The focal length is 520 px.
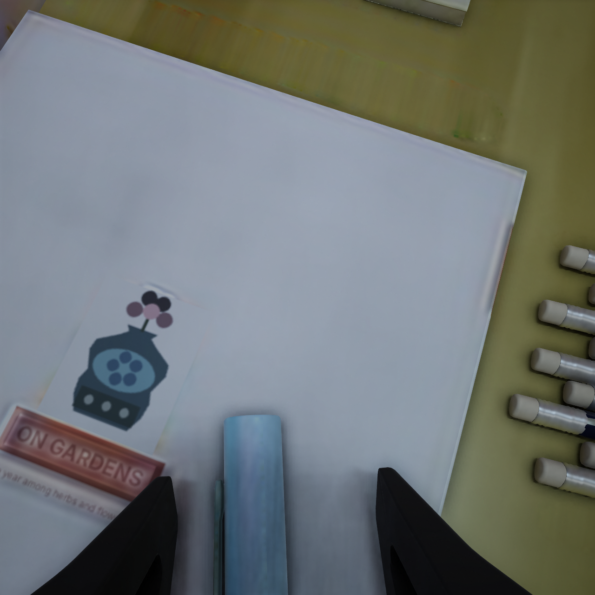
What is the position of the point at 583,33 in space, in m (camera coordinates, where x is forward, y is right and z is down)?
(0.194, 0.107, -0.099)

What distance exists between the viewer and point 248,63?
188 mm

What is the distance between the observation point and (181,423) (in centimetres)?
13.3

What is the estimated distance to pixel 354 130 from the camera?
0.162 metres

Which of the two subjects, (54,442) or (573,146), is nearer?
(54,442)

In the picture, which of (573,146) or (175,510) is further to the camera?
(573,146)

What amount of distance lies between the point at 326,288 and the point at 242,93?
2.78 inches

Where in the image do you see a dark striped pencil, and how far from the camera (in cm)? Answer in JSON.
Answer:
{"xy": [561, 418], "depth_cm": 14.1}

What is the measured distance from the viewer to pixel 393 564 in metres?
0.098

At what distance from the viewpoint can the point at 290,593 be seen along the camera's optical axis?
121mm

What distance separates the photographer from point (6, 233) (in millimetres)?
148

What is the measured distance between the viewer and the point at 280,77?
0.610ft

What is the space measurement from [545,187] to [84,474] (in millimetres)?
164

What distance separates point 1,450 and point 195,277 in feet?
0.214

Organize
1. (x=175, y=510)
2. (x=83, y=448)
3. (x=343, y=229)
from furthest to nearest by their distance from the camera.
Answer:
(x=343, y=229), (x=83, y=448), (x=175, y=510)

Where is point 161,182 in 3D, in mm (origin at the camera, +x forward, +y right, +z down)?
(154, -40, -34)

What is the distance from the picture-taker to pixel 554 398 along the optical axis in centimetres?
15.0

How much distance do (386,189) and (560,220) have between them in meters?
0.061
